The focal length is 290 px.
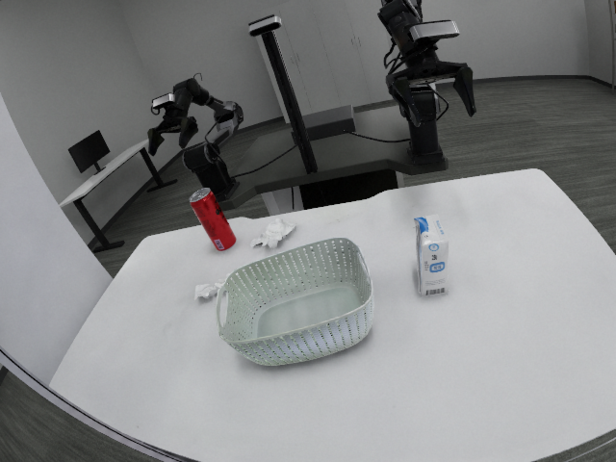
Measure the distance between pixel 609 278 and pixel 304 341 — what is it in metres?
0.49

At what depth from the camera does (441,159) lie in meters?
0.67

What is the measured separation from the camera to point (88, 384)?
43.3 centimetres

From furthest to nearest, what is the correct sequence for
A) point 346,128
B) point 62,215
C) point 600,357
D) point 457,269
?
point 346,128, point 62,215, point 457,269, point 600,357

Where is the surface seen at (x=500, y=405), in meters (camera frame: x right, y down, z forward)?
(0.223, 0.203, 0.249)

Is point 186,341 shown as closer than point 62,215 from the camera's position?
Yes

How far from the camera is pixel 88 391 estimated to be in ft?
1.37

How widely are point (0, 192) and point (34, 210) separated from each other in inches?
4.30

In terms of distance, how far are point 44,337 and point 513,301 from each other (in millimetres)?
961

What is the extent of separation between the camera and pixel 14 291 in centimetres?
42.8

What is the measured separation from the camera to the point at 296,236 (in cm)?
63.8

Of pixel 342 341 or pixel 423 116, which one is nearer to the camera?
pixel 342 341

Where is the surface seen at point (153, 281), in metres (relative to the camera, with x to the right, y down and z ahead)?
(-0.388, 0.127, 0.663)

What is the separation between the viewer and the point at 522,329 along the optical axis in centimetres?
31.0

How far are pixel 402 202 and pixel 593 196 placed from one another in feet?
6.12

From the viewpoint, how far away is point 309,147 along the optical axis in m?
0.78

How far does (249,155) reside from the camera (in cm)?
116.3

